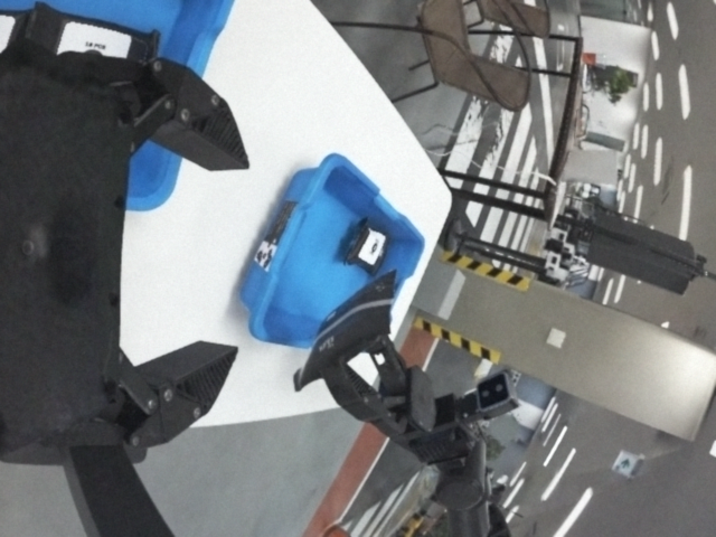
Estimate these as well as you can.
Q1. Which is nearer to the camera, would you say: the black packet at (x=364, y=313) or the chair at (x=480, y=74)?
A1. the black packet

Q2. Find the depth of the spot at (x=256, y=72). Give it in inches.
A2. 12.7 inches

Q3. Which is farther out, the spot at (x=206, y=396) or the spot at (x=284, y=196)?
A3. the spot at (x=284, y=196)

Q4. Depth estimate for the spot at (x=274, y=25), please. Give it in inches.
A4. 12.2 inches

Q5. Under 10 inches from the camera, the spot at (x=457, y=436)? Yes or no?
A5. no

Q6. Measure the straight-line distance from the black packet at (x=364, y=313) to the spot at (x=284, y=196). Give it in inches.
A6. 8.1 inches

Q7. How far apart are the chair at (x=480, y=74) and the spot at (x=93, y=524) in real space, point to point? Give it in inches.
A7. 64.9 inches

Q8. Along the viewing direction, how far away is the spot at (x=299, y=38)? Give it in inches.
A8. 13.5 inches

